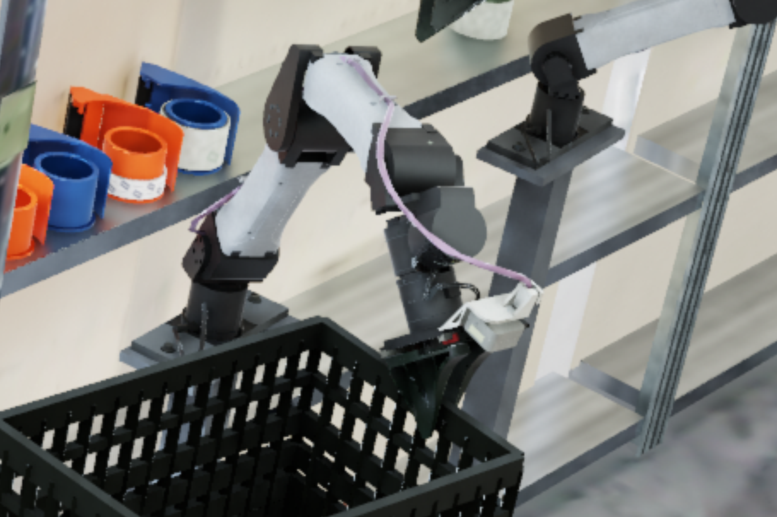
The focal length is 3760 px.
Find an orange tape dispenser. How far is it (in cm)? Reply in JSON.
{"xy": [134, 152], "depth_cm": 434.0}
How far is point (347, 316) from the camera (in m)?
5.090
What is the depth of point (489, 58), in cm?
494.3
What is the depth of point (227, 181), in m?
4.474
